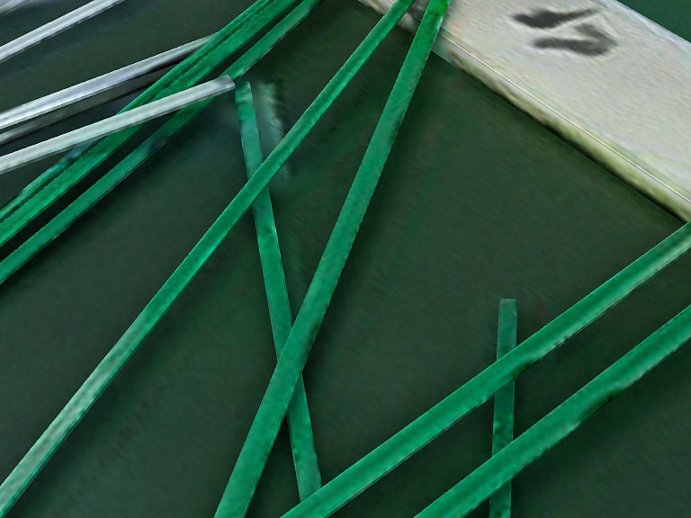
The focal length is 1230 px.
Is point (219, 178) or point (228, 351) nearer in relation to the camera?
point (228, 351)

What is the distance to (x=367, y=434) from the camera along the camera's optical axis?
0.193m

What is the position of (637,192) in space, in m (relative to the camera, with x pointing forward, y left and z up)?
(0.232, -0.055, 0.013)

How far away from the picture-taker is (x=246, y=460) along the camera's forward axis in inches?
7.24

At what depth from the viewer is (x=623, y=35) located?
0.854ft

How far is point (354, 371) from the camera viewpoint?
202mm

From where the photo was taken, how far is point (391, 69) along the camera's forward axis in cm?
26.1

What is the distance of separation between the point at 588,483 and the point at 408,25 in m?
0.121

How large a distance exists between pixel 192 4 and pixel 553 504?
5.94 inches

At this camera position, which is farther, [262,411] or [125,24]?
[125,24]

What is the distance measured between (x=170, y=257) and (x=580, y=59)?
0.310 feet

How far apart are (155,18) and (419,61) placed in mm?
66

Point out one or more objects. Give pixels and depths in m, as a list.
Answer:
- green plastic strip (563, 331): 0.194 m

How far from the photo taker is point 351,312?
0.212m

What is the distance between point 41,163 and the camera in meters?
0.243

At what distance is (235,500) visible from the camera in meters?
0.179

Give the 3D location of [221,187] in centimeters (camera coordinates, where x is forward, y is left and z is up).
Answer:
(23.6, 2.4, 1.4)

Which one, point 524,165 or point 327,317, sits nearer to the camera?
point 327,317
